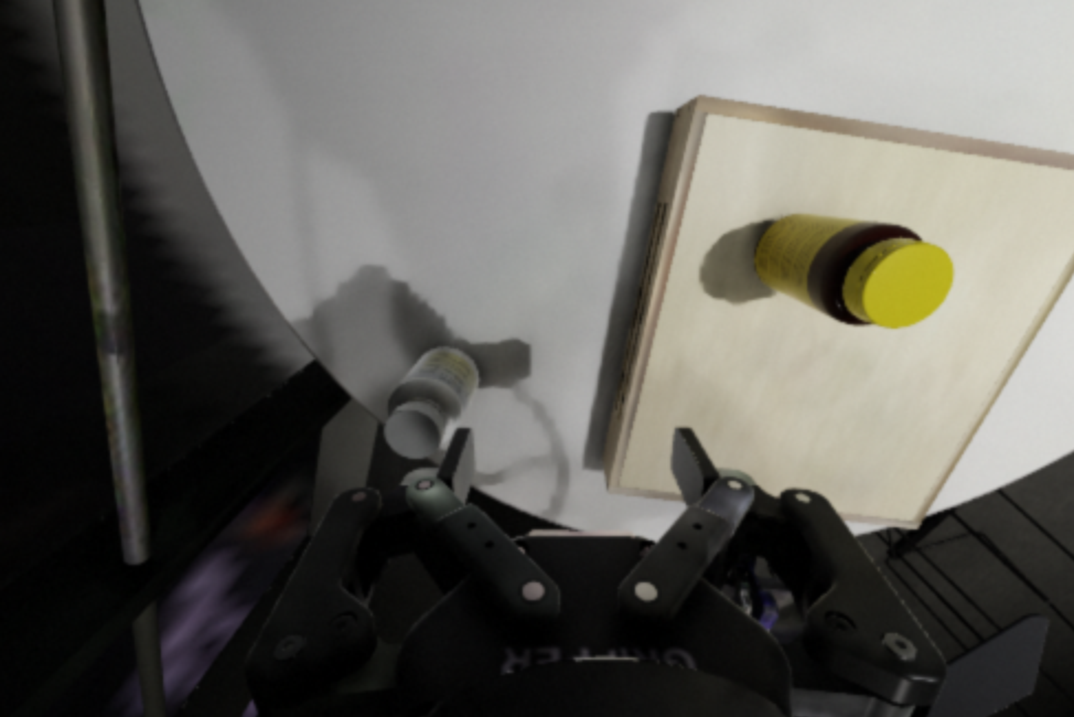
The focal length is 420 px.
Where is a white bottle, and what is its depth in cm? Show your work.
Pixel: (455, 376)
Edge pixels: (408, 375), (469, 405)
Span in the image = √((469 − 408)² + (405 − 375)²) = 68 px
Actual span ≈ 5.3 cm
Depth = focal length × actual span ÷ span in the image = 420 × 5.3 ÷ 68 = 32.7 cm
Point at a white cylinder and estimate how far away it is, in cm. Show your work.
Pixel: (417, 420)
Edge pixels: (394, 410), (434, 449)
Span in the image = √((434 − 394)² + (449 − 410)²) = 56 px
Actual span ≈ 3.9 cm
Depth = focal length × actual span ÷ span in the image = 420 × 3.9 ÷ 56 = 29.2 cm
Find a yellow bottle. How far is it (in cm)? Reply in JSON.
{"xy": [814, 274], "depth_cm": 21.9}
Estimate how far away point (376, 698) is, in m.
0.089
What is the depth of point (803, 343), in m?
0.317
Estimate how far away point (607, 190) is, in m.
0.328
